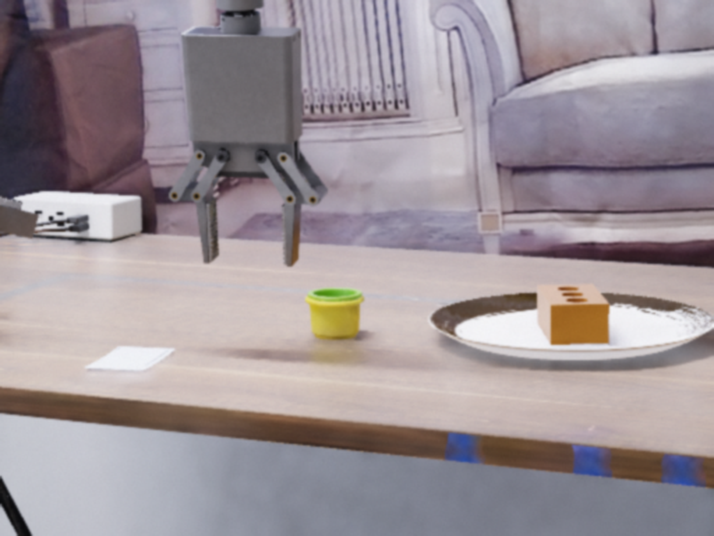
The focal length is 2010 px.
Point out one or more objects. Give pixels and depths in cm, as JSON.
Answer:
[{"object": "orange brick", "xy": [576, 318], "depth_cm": 178.8}, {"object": "yellow cup", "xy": [342, 323], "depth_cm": 184.1}, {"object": "green cup", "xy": [328, 295], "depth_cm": 187.8}, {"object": "white card", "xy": [141, 359], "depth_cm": 177.4}, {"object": "white plate", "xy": [668, 328], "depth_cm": 185.3}]

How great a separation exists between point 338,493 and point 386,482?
0.291 ft

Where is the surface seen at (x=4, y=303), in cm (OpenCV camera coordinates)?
(-35.8, 3.6, 204.0)

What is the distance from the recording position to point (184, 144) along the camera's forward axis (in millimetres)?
2430

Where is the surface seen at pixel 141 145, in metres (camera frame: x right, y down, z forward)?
(-0.263, -0.149, 2.450)

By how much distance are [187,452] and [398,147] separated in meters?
1.120

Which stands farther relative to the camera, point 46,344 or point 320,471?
point 320,471

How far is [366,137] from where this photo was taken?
7.632ft

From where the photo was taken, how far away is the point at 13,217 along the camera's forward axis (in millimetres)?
1856

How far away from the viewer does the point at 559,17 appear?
7.276ft

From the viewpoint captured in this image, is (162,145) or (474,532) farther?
(474,532)

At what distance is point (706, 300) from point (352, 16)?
56.2cm

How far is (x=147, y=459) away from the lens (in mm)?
3328

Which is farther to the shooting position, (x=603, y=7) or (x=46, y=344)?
(x=603, y=7)

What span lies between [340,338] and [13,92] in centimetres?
84.6

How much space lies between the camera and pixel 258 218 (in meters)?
2.411

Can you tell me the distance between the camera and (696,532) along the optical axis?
2.953m

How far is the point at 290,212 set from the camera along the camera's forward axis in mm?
1737
